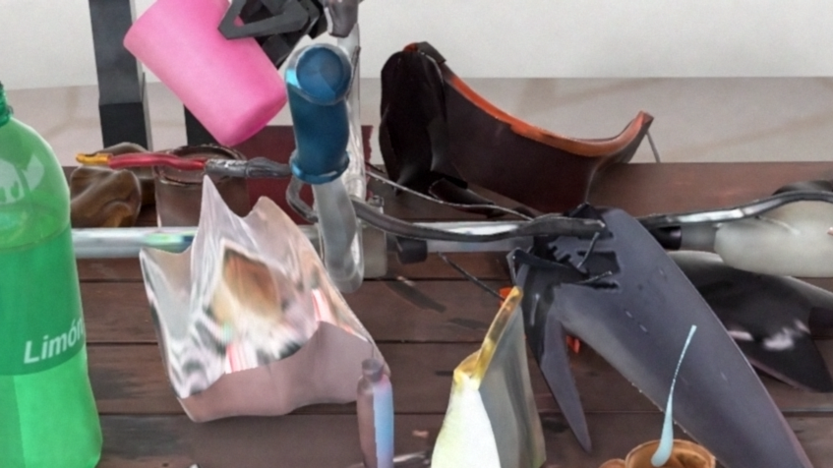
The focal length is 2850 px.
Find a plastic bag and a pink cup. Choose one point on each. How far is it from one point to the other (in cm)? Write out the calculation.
Plastic bag: pixel (216, 332), depth ~ 225.2 cm
Pink cup: pixel (229, 75), depth ~ 250.4 cm
Offset across the image ~ 24.2 cm
Depth offset = 250.4 - 225.2 = 25.2 cm
Straight-line distance = sqrt(offset across the image**2 + depth offset**2) = sqrt(24.2**2 + 25.2**2) = 34.9 cm
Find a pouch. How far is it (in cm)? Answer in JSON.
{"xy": [480, 426], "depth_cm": 207.2}
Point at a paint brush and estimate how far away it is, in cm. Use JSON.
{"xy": [228, 167], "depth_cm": 241.5}
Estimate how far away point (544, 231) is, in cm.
231.6
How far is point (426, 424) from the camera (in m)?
2.290
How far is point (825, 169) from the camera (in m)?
2.638
